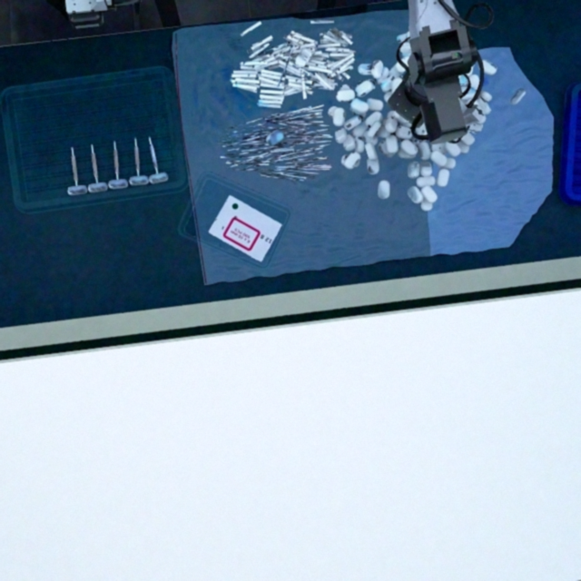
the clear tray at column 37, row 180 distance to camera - 157.6cm
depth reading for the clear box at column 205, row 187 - 158.3cm
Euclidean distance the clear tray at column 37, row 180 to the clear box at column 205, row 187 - 29.1cm
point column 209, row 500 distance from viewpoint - 112.8cm
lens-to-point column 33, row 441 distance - 112.4cm
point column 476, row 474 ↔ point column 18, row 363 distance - 58.8cm
